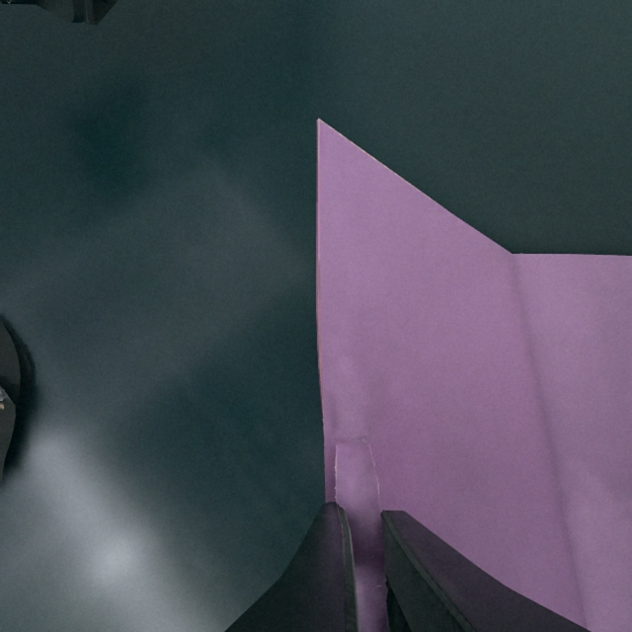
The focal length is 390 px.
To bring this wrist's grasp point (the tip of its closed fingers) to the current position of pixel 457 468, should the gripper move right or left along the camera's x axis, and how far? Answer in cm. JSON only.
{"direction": "right", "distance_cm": 3.6}

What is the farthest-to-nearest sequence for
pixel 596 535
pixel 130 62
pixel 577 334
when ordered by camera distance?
pixel 130 62 > pixel 577 334 > pixel 596 535

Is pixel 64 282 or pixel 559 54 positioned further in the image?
pixel 559 54

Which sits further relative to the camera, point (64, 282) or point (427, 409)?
point (64, 282)

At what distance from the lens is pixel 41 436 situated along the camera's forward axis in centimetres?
18.0

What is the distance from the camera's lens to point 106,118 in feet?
0.796

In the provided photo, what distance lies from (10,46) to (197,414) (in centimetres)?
28.5

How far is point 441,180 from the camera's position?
0.233 metres

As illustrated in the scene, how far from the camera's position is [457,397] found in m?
0.134

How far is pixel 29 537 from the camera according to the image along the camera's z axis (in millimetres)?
166

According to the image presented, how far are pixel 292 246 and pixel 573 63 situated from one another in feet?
0.790

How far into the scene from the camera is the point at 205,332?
0.198 metres

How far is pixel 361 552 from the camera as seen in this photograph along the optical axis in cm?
6.8

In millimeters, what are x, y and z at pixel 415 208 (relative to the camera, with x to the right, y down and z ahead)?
(39, -42, 150)

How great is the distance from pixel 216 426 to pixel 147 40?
26.5cm

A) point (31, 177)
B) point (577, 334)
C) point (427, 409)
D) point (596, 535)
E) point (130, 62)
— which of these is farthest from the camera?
point (130, 62)

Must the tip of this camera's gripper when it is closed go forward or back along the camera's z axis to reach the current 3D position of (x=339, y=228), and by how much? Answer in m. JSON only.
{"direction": "forward", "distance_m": 0.037}

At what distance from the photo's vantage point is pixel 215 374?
0.191 m

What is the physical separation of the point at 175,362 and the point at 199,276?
0.157 feet

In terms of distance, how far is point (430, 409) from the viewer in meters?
0.121

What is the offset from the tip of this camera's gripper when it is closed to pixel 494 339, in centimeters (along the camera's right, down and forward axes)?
(6.8, -3.5, 8.7)

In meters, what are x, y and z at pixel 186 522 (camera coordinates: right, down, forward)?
(-0.057, 0.091, 0.169)

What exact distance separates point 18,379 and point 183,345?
0.249 ft

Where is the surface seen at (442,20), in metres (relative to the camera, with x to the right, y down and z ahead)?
(0.092, -0.214, 0.279)

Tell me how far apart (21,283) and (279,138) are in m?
0.167

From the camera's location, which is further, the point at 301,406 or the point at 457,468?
the point at 301,406

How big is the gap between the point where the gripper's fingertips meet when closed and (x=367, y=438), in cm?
2.0
